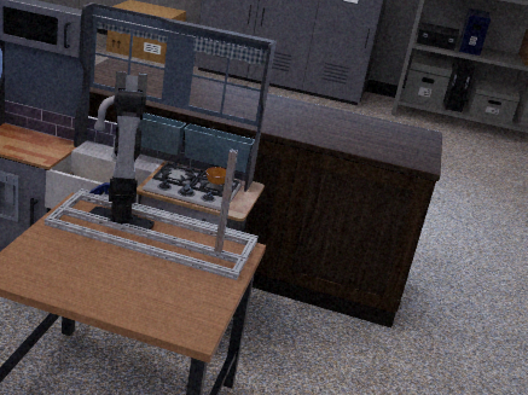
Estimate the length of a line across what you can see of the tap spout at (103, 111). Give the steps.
Real size ≈ 12.1 cm
Opposite edges: (97, 131), (108, 97)
Size in pixels = √((108 - 97)² + (131 - 97)²) = 36 px
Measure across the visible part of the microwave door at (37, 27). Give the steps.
Real size ≈ 15.2 cm
Opposite edges: (34, 48), (42, 7)
Size in pixels = √((42 - 34)² + (48 - 7)²) = 42 px
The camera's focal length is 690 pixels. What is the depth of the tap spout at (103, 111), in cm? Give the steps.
Distance from the camera = focal length · real size / size in pixels = 690 · 12.1 / 36 = 231.9 cm
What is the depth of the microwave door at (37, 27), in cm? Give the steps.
Distance from the camera = focal length · real size / size in pixels = 690 · 15.2 / 42 = 249.7 cm
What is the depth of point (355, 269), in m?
2.66
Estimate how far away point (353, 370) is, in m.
2.45
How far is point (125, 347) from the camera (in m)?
2.40
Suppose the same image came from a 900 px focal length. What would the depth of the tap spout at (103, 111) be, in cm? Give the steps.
Distance from the camera = focal length · real size / size in pixels = 900 · 12.1 / 36 = 302.5 cm
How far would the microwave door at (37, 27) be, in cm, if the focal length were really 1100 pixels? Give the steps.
Distance from the camera = focal length · real size / size in pixels = 1100 · 15.2 / 42 = 398.1 cm
